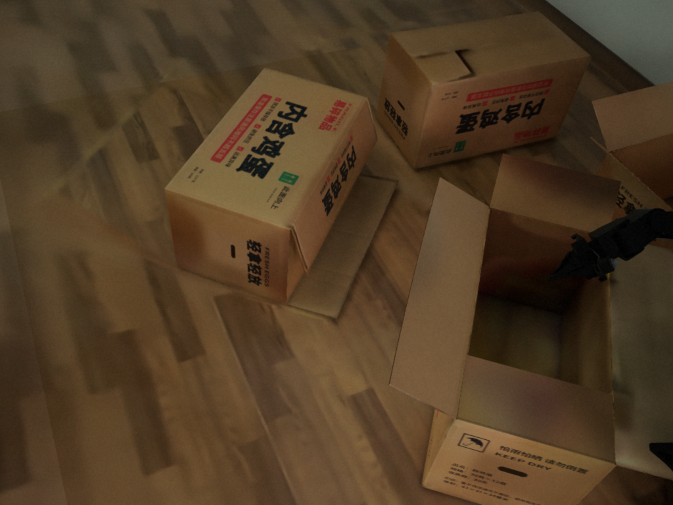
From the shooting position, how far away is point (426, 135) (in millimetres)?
2074

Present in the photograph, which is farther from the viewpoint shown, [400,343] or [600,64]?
[600,64]

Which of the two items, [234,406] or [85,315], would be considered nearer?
[234,406]

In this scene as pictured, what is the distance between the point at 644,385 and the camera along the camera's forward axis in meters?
1.28

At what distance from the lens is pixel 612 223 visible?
1321 mm

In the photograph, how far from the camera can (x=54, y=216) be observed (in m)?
1.90

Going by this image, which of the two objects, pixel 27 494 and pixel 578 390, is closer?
pixel 578 390

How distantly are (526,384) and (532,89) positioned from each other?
121.0cm

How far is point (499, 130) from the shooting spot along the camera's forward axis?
2.20 meters

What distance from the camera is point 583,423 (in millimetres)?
1212

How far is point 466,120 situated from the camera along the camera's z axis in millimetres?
2096

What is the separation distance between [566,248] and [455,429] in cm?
64.3

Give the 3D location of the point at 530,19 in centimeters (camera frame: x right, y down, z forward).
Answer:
(68.8, -82.6, 223.9)

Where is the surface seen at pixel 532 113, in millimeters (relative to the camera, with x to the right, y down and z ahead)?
(686, -486, 2209)

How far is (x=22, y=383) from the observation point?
5.023 feet

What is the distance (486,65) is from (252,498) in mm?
1453

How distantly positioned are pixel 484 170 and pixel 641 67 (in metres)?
0.92
